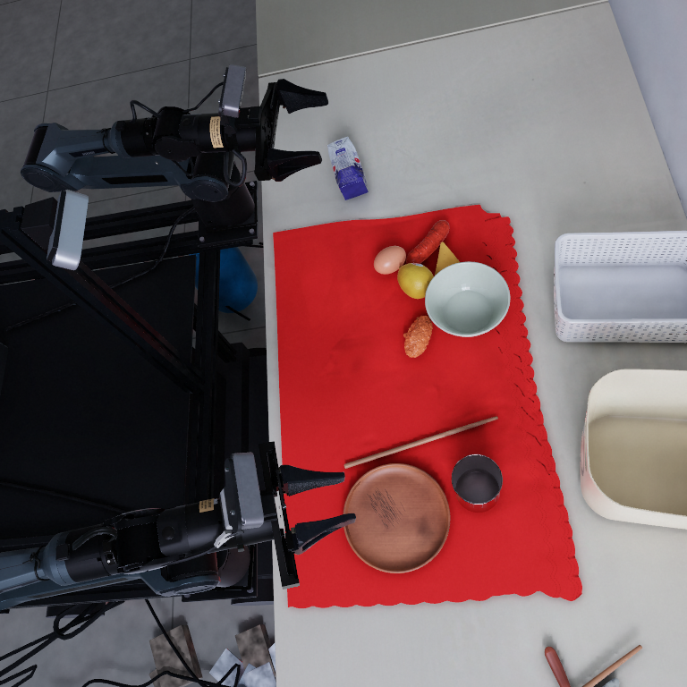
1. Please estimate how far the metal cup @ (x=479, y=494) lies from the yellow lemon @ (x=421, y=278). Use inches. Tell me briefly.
Estimated: 13.4 inches.
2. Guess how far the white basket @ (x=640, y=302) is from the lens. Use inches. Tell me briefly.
The depth is 39.8 inches.
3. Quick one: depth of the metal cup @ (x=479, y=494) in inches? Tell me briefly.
Estimated at 37.0 inches.
